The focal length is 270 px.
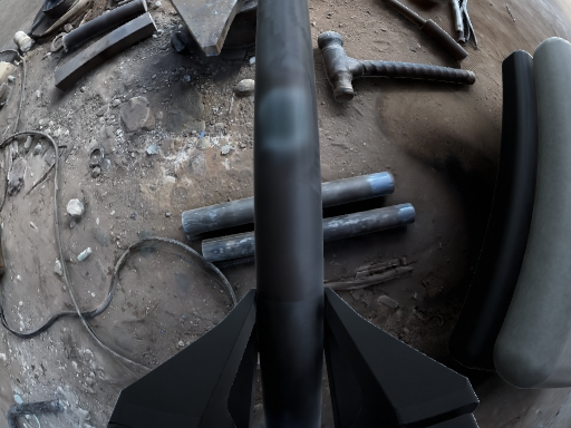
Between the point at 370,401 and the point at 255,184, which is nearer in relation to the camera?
the point at 370,401

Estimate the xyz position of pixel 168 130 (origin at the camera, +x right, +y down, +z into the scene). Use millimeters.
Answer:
(-167, -119, 342)

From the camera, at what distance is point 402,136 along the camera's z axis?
1.151 feet

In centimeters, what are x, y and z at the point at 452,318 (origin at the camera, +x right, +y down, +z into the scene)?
(26.1, 16.3, 33.6)

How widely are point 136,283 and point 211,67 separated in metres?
0.339

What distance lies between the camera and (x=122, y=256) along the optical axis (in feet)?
1.058

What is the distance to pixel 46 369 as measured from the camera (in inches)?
12.51

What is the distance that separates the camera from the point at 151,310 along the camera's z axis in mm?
323

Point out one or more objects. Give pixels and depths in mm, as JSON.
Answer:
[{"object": "grey pipe", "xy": [207, 214], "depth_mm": 301}, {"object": "grey hammer", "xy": [334, 56], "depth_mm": 322}, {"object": "dark round rod", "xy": [96, 25], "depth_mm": 323}, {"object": "dark metal pipe", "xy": [286, 320], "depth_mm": 91}]

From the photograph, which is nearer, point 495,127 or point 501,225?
point 501,225

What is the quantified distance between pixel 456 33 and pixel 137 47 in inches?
24.42

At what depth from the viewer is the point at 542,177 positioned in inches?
7.74

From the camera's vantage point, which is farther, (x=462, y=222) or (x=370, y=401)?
(x=462, y=222)

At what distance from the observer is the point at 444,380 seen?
0.040 m

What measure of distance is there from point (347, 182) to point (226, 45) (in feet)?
0.919

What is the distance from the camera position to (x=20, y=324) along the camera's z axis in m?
0.314

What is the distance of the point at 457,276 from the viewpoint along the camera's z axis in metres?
0.340

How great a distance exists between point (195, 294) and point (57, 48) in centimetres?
57.8
